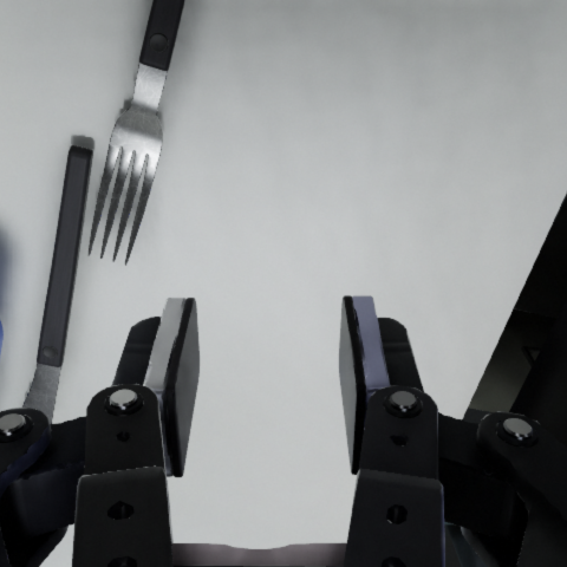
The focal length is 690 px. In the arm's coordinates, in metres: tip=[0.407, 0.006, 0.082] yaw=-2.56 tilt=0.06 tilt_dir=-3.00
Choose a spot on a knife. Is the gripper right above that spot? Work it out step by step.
Knife: at (65, 246)
Going straight down, the gripper lands at: (254, 143)
Gap right in the picture ~ -0.083 m
Gap up in the picture ~ -0.041 m
Picture right, in the arm's axes = (cos(yaw), sin(yaw)) = (cos(-2.56), sin(-2.56)) = (-0.836, -0.549)
Picture up, in the arm's axes = (-sin(yaw), cos(yaw)) = (0.549, -0.836)
Move = gap right * picture right + gap up * picture up = -0.083 * (-0.836, -0.549) + (-0.041) * (0.549, -0.836) = (0.047, 0.080) m
Target = tip + move = (0.407, 0.006) + (0.047, 0.080) = (0.454, 0.086) m
Length of the move = sqrt(0.047**2 + 0.080**2) = 0.093 m
Lined up (within 0.02 m)? 0.093 >= 0.02, so no
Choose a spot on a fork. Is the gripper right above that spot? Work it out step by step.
Fork: at (135, 126)
Going straight down, the gripper lands at: (254, 143)
Gap right in the picture ~ -0.049 m
Gap up in the picture ~ 0.009 m
Picture right, in the arm's axes = (cos(yaw), sin(yaw)) = (cos(-2.56), sin(-2.56)) = (-0.836, -0.549)
Picture up, in the arm's axes = (-sin(yaw), cos(yaw)) = (0.549, -0.836)
Move = gap right * picture right + gap up * picture up = -0.049 * (-0.836, -0.549) + 0.009 * (0.549, -0.836) = (0.046, 0.019) m
Target = tip + move = (0.407, 0.006) + (0.046, 0.019) = (0.453, 0.025) m
Length of the move = sqrt(0.046**2 + 0.019**2) = 0.050 m
Lined up (within 0.02 m)? 0.050 >= 0.02, so no
